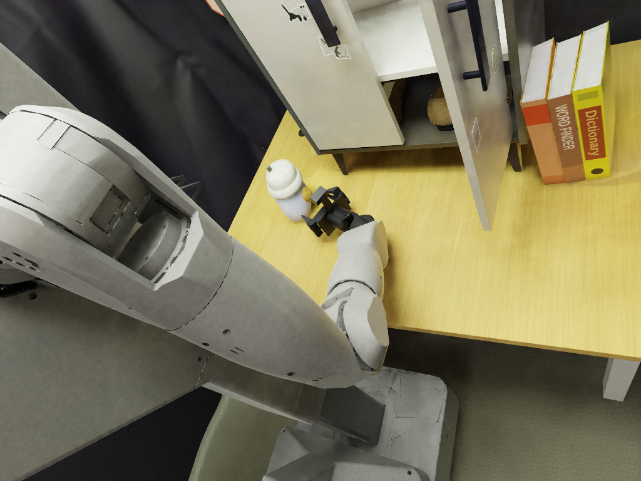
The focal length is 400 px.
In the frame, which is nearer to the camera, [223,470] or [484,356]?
[484,356]

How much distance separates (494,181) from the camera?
0.757 metres

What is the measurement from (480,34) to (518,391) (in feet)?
4.196

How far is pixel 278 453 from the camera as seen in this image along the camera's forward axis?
1.259 meters

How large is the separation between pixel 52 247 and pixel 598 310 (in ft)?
2.797

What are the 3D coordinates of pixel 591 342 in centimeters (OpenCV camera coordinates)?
(48.9, 18.5, 72.0)

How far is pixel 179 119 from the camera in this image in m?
1.650

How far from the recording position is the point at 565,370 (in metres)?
1.347

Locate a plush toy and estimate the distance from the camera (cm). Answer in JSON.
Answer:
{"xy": [285, 175], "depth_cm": 110.8}

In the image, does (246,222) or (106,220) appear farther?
(246,222)

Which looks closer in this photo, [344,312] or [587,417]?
[344,312]

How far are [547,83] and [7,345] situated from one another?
0.912m

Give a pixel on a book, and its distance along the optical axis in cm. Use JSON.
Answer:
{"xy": [595, 111], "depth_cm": 73.4}

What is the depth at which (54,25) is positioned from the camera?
4.138ft

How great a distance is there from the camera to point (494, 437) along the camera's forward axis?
1339 mm

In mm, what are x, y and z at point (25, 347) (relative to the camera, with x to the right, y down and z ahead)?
(-305, 111, 413)

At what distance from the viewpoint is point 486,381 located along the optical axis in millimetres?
1440

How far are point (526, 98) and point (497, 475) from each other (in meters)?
1.164

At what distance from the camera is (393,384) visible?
133.8 centimetres
